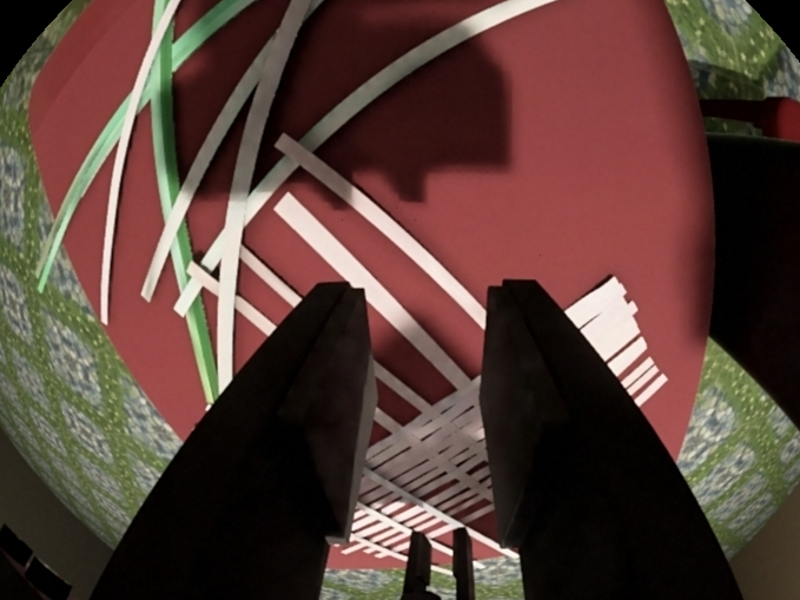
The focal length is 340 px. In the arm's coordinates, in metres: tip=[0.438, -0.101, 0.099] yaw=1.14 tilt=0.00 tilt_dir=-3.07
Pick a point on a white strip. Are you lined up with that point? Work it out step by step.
White strip: at (350, 106)
Where the gripper would land: (429, 238)
Error right in the image ≈ -0.032 m
Error up in the image ≈ 0.065 m
Image right, in the arm's axes = (cos(yaw), sin(yaw)) = (cos(1.14), sin(1.14)) = (0.418, 0.909)
Image up, in the arm's axes = (-sin(yaw), cos(yaw)) = (-0.909, 0.418)
Move = error right · image right + error up · image up = -0.032 · (0.418, 0.909) + 0.065 · (-0.909, 0.418) = (-0.072, -0.002) m
Goal = tip + move = (0.438, -0.101) + (-0.072, -0.002) = (0.366, -0.103) m
Length of the move = √((-0.072)² + (-0.002)²) = 0.072 m
Lined up (within 0.02 m)? 0.072 ≥ 0.02, so no
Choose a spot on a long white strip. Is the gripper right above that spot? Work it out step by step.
Long white strip: at (133, 103)
Where the gripper would land: (429, 238)
Error right in the image ≈ -0.162 m
Error up in the image ≈ 0.108 m
Image right, in the arm's axes = (cos(yaw), sin(yaw)) = (cos(1.14), sin(1.14)) = (0.418, 0.909)
Image up, in the arm's axes = (-sin(yaw), cos(yaw)) = (-0.909, 0.418)
Move = error right · image right + error up · image up = -0.162 · (0.418, 0.909) + 0.108 · (-0.909, 0.418) = (-0.166, -0.102) m
Goal = tip + move = (0.438, -0.101) + (-0.166, -0.102) = (0.272, -0.203) m
Length of the move = √((-0.166)² + (-0.102)²) = 0.195 m
Lined up (within 0.02 m)? 0.195 ≥ 0.02, so no
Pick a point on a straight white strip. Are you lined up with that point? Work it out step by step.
Straight white strip: at (437, 514)
Where the gripper would land: (429, 238)
Error right in the image ≈ 0.005 m
Error up in the image ≈ -0.228 m
Image right, in the arm's axes = (cos(yaw), sin(yaw)) = (cos(1.14), sin(1.14)) = (0.418, 0.909)
Image up, in the arm's axes = (-sin(yaw), cos(yaw)) = (-0.909, 0.418)
Move = error right · image right + error up · image up = 0.005 · (0.418, 0.909) + (-0.228) · (-0.909, 0.418) = (0.209, -0.091) m
Goal = tip + move = (0.438, -0.101) + (0.209, -0.091) = (0.647, -0.192) m
Length of the move = √(0.209² + (-0.091)²) = 0.228 m
Lined up (within 0.02 m)? 0.228 ≥ 0.02, so no
